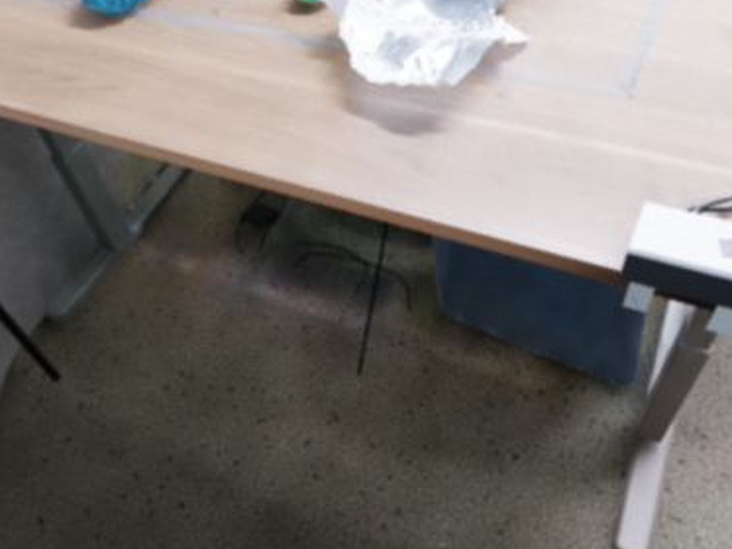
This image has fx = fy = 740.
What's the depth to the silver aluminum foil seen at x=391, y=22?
1032 mm
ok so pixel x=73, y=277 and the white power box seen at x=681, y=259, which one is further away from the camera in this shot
pixel x=73, y=277
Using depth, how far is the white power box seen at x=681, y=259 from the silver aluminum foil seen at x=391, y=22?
513 mm
